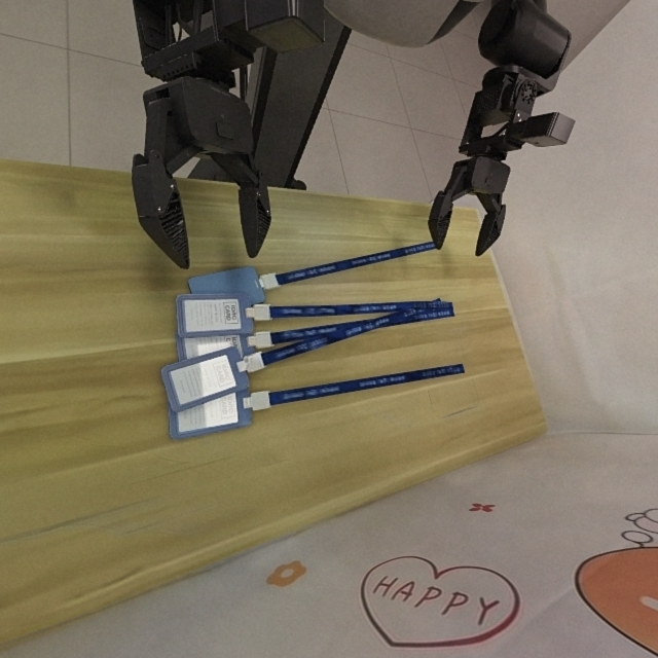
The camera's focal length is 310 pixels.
(1) What's the distance from my viewpoint to the blue badge holder near <230, 305> (millimetres)? Reply in plain English.
Solution: 489 mm, roughly.
(2) Out of the surface at <218, 105> and the blue lanyard near <331, 328>, which one is the farther away? Reply in plain English.
Solution: The blue lanyard near <331, 328> is further away.
(3) The surface at <290, 174> is less than 2000 mm from camera, true? (Y/N)
Solution: Y
